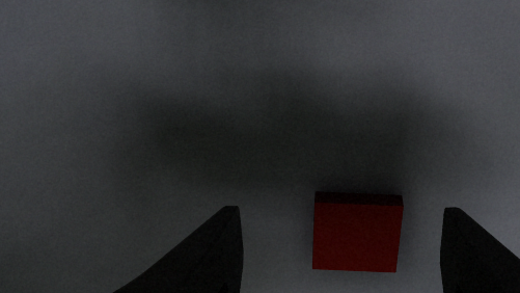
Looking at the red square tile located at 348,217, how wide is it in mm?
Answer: 26 millimeters
